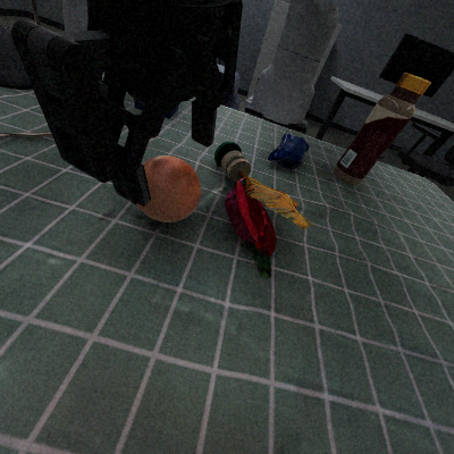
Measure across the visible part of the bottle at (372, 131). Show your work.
Actual span: about 5.2 cm
Opposite edges: (363, 125), (390, 144)
Span in pixels = sqrt((390 - 363)^2 + (144 - 125)^2) = 33 px
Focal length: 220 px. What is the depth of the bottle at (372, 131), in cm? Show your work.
Depth = focal length * actual span / span in pixels = 220 * 5.2 / 33 = 34.7 cm
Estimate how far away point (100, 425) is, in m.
0.109
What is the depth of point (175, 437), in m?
0.113
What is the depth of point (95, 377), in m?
0.122
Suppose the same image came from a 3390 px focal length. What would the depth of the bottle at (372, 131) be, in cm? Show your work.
Depth = focal length * actual span / span in pixels = 3390 * 5.2 / 33 = 534.2 cm
